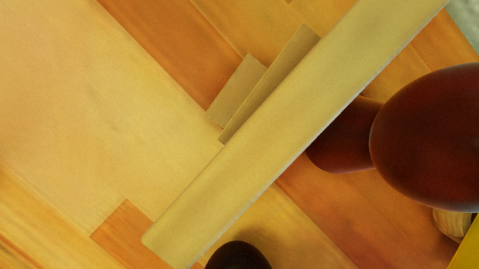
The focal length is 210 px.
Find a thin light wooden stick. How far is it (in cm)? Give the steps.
Location: (342, 52)
Edge pixels: (284, 79), (329, 123)
Span in the image = √((329 − 284)² + (123 − 79)²) = 63 px
Real span ≈ 1.0 cm
Distance from the camera = focal length × real span / span in the image = 210 × 1.0 / 63 = 3.3 cm
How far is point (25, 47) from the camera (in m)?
0.09
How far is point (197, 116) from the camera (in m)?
0.10
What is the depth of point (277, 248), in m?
0.11
